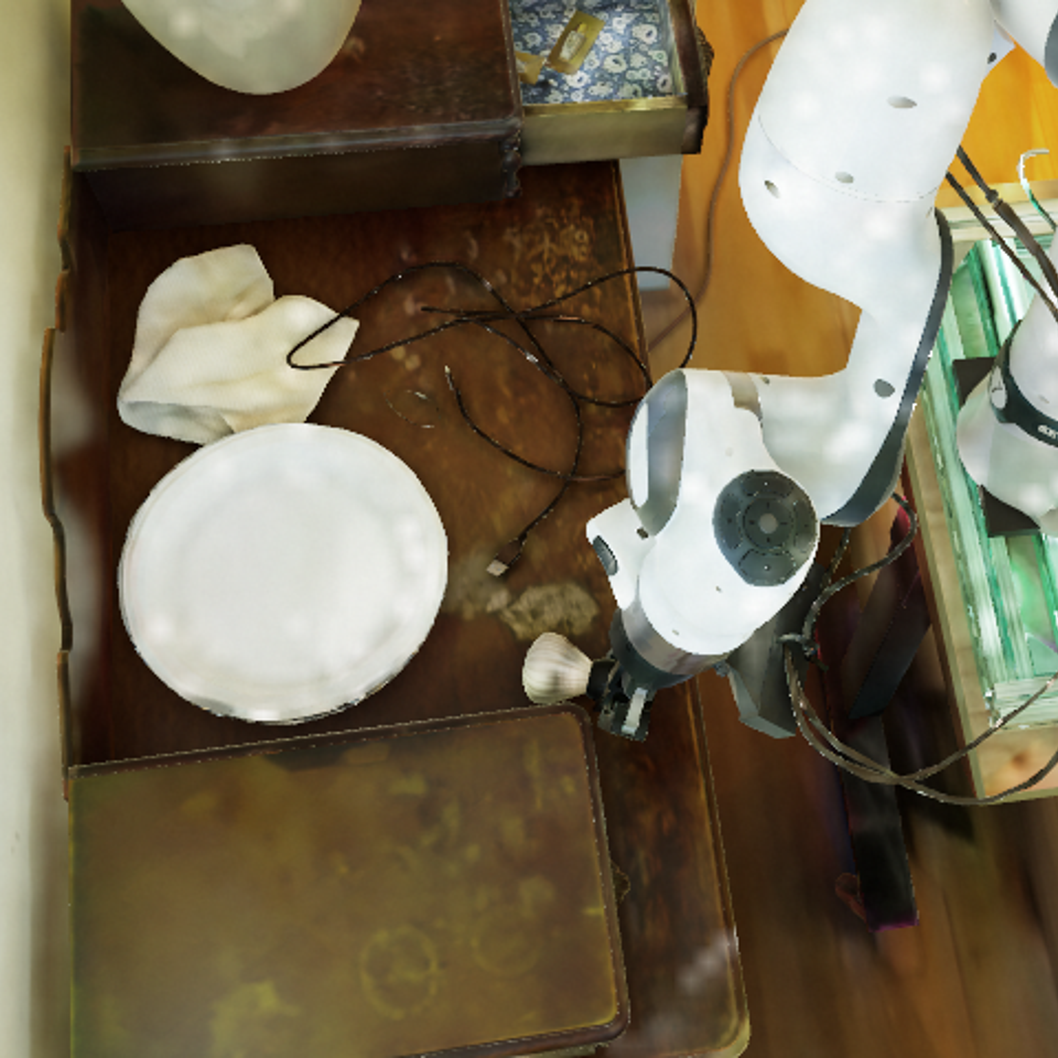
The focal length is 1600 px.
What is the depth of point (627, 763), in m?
1.293
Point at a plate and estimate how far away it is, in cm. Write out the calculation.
Position in the image: (333, 547)
Edge pixels: (159, 676), (409, 468)
Apparent size = sqrt((409 - 159)^2 + (676 - 468)^2) = 325 px
Actual size ≈ 25.7 cm
Distance from the camera = focal length * actual size / apparent size = 1600 * 25.7 / 325 = 126.5 cm
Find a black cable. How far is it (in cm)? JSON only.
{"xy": [505, 556], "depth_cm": 134.2}
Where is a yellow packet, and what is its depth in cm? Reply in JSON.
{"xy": [574, 56], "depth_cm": 152.0}
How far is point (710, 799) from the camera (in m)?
1.290
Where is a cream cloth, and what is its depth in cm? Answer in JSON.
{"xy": [212, 331], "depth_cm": 136.0}
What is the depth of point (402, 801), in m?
1.146
